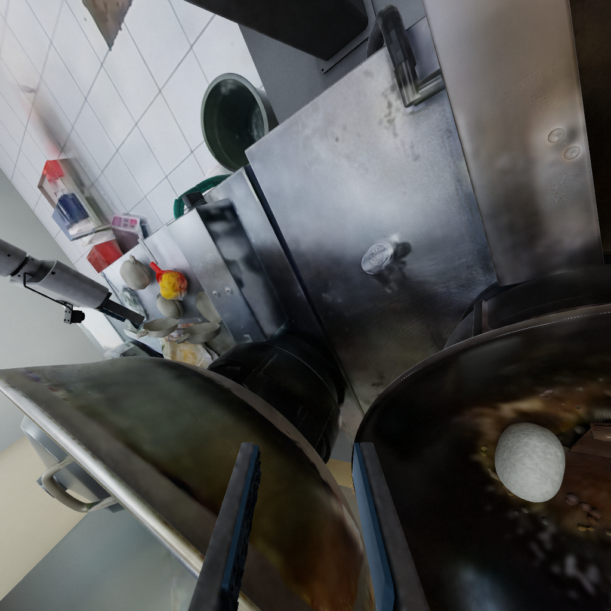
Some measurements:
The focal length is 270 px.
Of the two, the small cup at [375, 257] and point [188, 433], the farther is the small cup at [375, 257].
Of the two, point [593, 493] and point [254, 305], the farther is point [254, 305].
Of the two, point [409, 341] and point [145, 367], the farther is point [409, 341].
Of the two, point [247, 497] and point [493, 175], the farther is point [493, 175].
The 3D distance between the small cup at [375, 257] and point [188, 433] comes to 29.8 cm.
